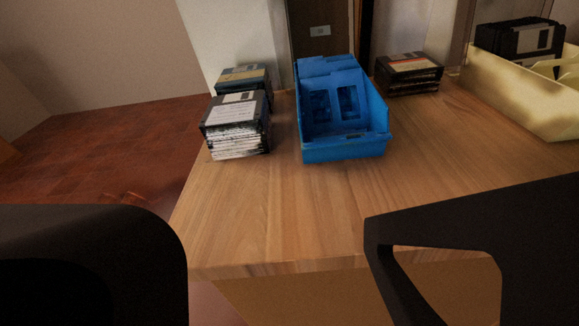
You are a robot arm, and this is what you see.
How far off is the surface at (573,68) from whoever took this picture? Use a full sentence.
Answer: The estimated depth of the surface at (573,68) from the camera is 35.1 cm.
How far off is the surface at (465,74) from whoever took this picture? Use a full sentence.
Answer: The estimated depth of the surface at (465,74) from the camera is 42.5 cm.
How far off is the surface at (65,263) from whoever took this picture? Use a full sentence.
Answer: The estimated depth of the surface at (65,263) from the camera is 2.1 cm.
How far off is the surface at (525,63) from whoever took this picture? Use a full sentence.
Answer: The estimated depth of the surface at (525,63) from the camera is 36.7 cm.
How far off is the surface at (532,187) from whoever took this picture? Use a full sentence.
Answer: The estimated depth of the surface at (532,187) from the camera is 3.2 cm.
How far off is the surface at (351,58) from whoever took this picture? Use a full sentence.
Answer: The estimated depth of the surface at (351,58) from the camera is 44.1 cm.
